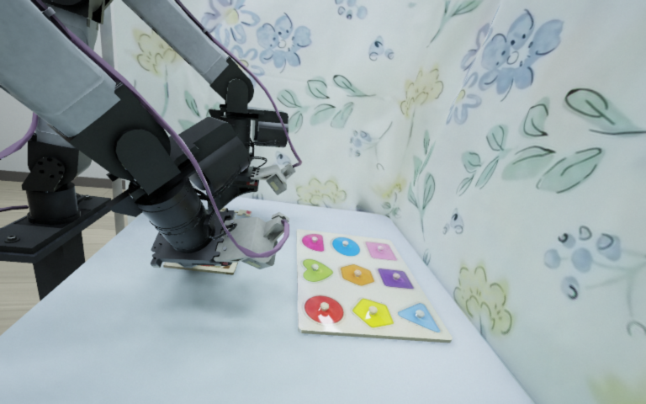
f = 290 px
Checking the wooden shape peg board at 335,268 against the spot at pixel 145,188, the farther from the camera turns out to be the wooden shape peg board at 335,268.
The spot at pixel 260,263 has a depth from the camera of 37 cm.
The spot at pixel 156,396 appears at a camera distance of 28 cm.
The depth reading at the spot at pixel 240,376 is 32 cm.
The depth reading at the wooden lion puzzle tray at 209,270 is 47 cm.
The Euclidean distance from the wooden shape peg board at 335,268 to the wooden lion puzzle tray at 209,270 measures 21 cm.
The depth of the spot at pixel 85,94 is 21 cm.
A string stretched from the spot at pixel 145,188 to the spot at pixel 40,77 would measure 10 cm.
